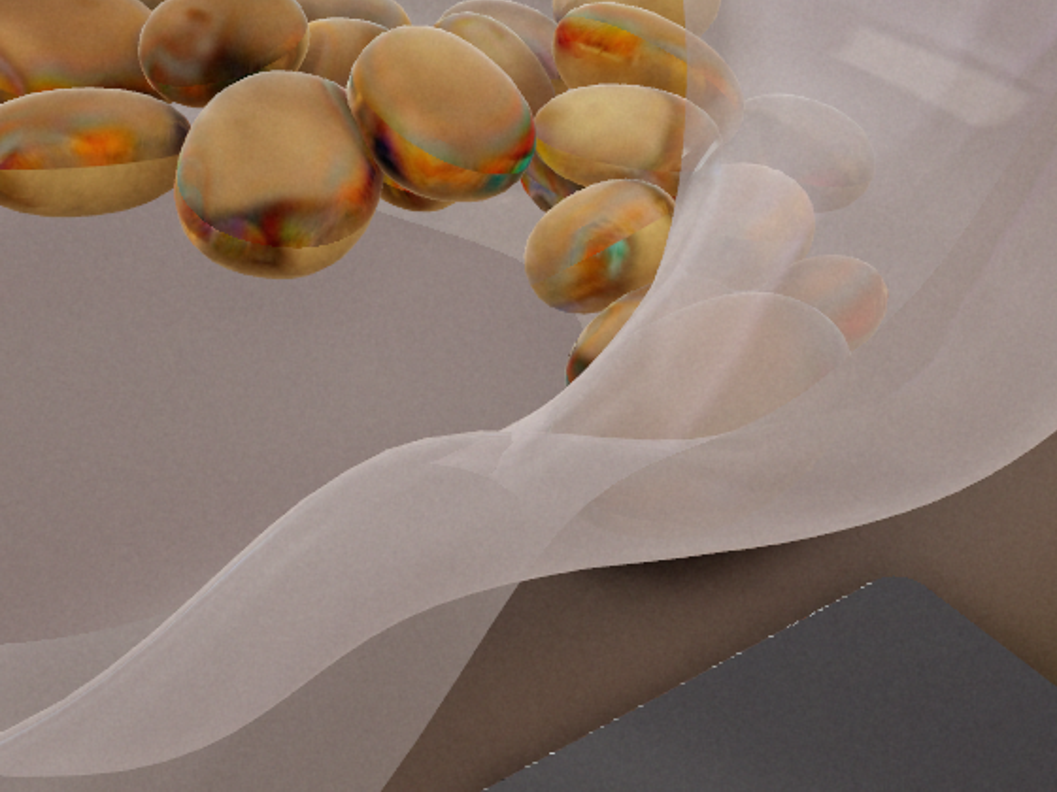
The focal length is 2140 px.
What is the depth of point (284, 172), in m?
0.576
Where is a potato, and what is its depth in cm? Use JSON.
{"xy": [242, 181], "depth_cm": 57.4}
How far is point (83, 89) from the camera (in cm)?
60.9
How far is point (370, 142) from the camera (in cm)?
59.5
